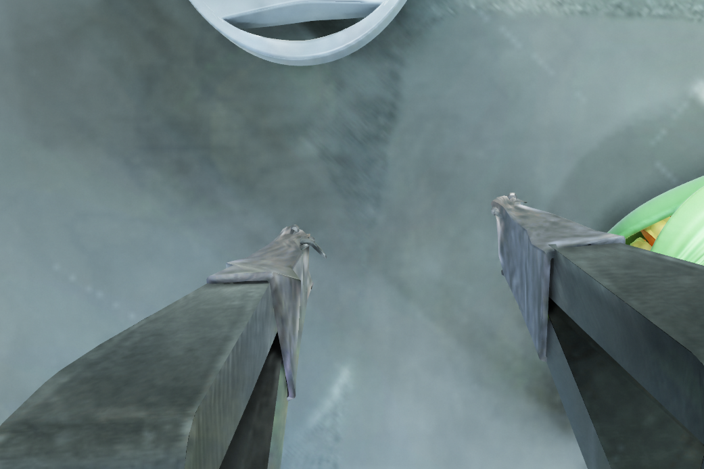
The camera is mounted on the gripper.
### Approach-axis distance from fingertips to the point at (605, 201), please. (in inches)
about 2.2 inches

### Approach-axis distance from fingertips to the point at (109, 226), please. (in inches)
about 2.8 inches

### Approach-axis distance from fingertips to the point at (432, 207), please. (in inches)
about 2.5 inches

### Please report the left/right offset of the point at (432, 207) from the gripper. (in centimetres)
right 1.3 centimetres

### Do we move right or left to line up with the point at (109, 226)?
left

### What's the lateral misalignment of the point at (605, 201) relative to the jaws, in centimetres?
right 6.2 centimetres

